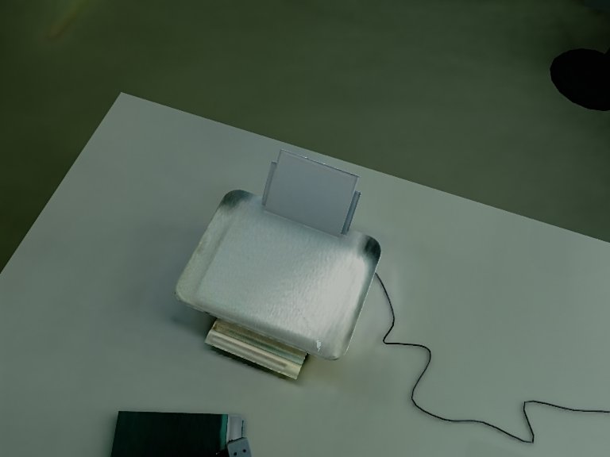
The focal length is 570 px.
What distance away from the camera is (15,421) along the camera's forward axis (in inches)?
51.72

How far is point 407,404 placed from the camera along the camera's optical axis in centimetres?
139.2

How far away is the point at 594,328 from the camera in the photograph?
1.523 m

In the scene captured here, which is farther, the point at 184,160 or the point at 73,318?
the point at 184,160

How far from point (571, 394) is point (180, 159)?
1.245m

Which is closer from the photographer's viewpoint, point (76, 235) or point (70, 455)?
point (70, 455)

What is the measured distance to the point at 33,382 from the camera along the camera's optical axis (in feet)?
4.462

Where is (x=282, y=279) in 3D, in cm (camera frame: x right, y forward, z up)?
(-5.4, 136.8, -12.3)

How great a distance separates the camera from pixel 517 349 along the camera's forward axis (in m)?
1.480

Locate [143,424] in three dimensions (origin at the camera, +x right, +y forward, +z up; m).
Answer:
(-0.371, 1.308, -0.451)

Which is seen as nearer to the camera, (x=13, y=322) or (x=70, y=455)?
(x=70, y=455)

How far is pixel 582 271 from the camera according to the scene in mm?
1608

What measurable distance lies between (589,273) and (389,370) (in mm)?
658

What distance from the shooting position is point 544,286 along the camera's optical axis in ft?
5.175

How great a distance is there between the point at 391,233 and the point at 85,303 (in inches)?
33.40

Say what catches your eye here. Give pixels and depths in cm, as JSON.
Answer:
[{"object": "white printer", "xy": [303, 279], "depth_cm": 137.1}]

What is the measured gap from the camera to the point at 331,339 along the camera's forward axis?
4.269 ft

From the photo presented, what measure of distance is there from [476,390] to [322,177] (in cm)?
65.5
